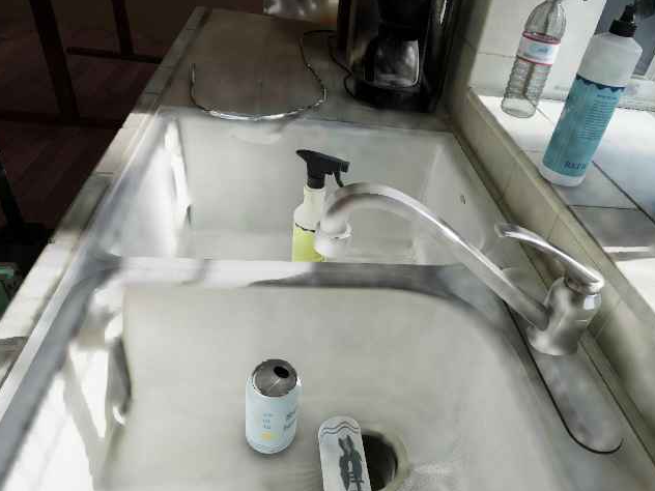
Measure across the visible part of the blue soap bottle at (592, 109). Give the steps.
Real size ~ 5.9 cm
Endpoints: (567, 98), (611, 118)
Size in the image = sqrt((611 - 567)**2 + (118 - 98)**2) = 48 px
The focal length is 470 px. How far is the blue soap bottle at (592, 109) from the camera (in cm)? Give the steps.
Depth = focal length * real size / size in the image = 470 * 5.9 / 48 = 57.8 cm
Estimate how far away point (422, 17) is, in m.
0.94
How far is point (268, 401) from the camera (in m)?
0.50
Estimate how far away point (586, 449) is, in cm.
42.6
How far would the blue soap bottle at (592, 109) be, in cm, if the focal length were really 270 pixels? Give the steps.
Depth = focal length * real size / size in the image = 270 * 5.9 / 48 = 33.2 cm
